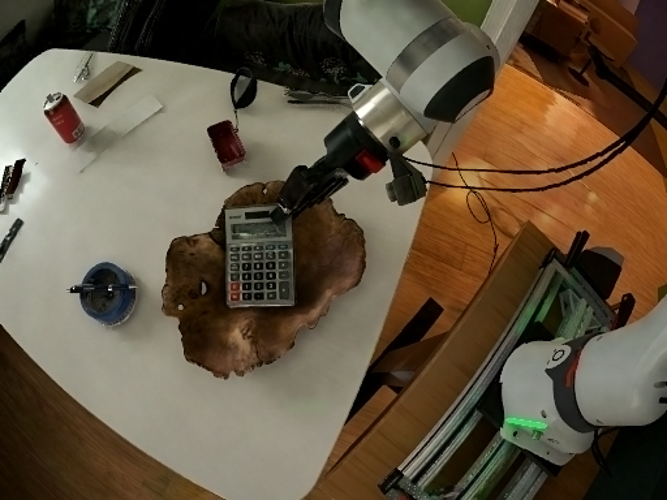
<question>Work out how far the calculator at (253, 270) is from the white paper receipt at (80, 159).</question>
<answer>From the calculator at (253, 270) to the white paper receipt at (80, 159) it is 513 mm.</answer>
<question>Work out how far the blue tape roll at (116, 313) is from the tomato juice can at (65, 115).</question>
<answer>From the blue tape roll at (116, 313) to the tomato juice can at (65, 115) it is 470 mm.</answer>
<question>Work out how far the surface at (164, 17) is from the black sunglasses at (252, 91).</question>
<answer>From the surface at (164, 17) to the black sunglasses at (252, 91) it is 593 mm.</answer>
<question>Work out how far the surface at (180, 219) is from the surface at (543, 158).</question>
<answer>From the surface at (180, 219) to the surface at (543, 158) it is 1996 mm.</answer>
